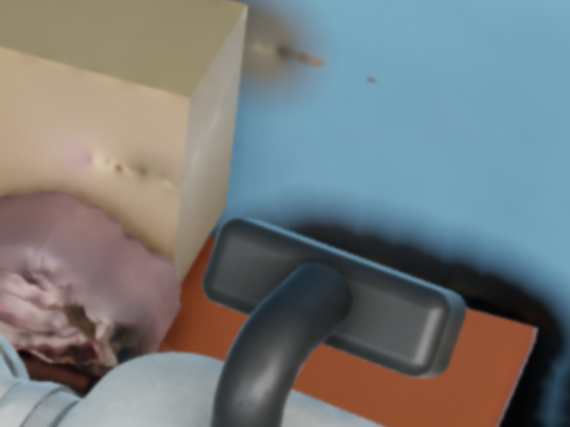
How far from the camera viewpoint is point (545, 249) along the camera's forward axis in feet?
8.099

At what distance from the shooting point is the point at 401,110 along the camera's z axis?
2.438 metres

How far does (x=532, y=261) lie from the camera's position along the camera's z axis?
2.479m

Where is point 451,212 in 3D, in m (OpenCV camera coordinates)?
(0.124, -0.001, 2.477)

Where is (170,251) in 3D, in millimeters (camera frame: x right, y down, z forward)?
(-81, 27, 2370)

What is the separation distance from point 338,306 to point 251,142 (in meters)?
0.921

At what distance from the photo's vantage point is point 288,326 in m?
1.551

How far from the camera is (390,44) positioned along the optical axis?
94.81 inches

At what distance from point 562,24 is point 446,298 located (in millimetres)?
791

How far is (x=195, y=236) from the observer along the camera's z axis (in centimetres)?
242.1

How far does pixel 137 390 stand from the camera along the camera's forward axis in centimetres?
163.2

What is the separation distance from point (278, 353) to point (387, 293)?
75mm

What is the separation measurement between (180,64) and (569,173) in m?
0.308

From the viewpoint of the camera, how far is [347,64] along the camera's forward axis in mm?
2430

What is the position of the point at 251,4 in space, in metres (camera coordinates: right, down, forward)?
(-0.024, -0.152, 2.427)

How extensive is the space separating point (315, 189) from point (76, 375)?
0.277 metres

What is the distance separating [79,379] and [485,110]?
1.169 ft

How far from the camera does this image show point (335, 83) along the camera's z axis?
8.015 ft
